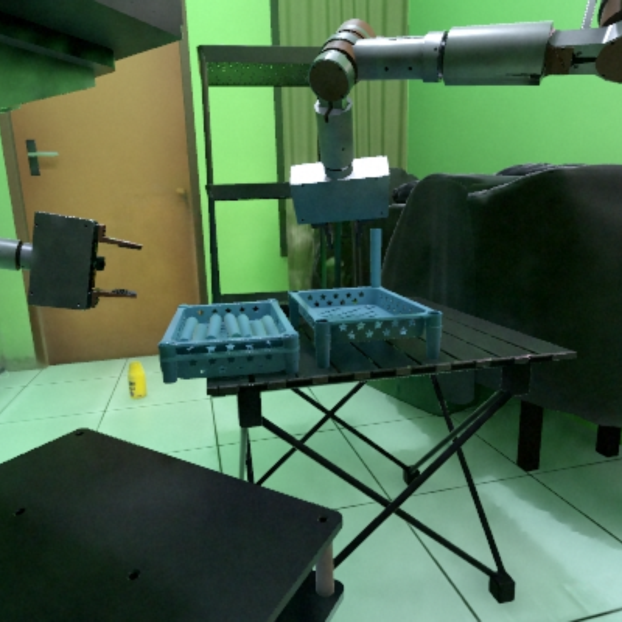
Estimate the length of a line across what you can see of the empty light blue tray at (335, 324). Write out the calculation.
Actual size ≈ 22.0 cm
Opposite edges: (303, 317), (433, 310)
Apparent size = √((433 − 303)² + (317 − 310)²) = 130 px
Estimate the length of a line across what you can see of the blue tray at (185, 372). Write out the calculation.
Actual size ≈ 18.1 cm
Opposite edges: (161, 370), (298, 358)
Apparent size = √((298 − 161)² + (370 − 358)²) = 138 px
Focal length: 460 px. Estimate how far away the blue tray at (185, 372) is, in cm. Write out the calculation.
Distance = focal length × actual size / apparent size = 460 × 18.1 / 138 = 60.3 cm
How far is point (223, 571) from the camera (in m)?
0.424
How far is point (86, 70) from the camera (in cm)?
38.4
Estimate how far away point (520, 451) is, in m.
1.242
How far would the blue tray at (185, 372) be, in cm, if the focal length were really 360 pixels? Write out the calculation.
Distance = focal length × actual size / apparent size = 360 × 18.1 / 138 = 47.2 cm
